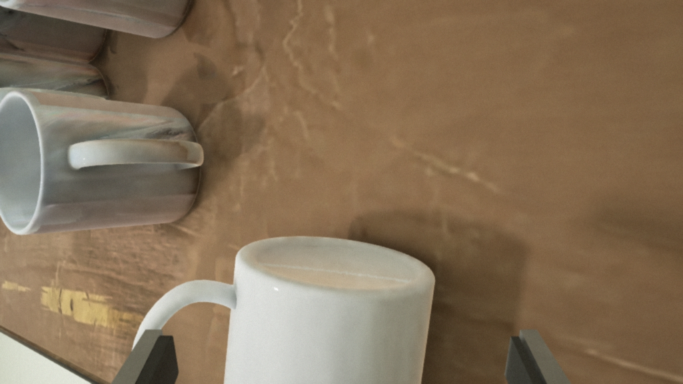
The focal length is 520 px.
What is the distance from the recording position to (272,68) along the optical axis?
295mm

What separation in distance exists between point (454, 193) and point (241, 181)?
5.68 inches

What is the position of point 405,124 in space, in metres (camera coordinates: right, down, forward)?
(0.030, -0.031, 0.239)

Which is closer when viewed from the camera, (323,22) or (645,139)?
(645,139)

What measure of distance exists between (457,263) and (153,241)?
0.813ft

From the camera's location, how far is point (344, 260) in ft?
0.73

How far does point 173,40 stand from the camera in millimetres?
359

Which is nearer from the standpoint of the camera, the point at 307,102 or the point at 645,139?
the point at 645,139

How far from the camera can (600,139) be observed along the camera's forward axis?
18.6 cm

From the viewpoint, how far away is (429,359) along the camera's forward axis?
0.770 feet

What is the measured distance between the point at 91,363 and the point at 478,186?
399mm

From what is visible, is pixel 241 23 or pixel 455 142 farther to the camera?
pixel 241 23

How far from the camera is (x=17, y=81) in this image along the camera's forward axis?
1.205ft

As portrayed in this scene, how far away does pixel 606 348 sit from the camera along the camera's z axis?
0.614 feet

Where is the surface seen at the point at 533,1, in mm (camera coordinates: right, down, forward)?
(74, -74, 200)

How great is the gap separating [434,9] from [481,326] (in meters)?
0.14

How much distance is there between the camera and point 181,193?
1.097 ft
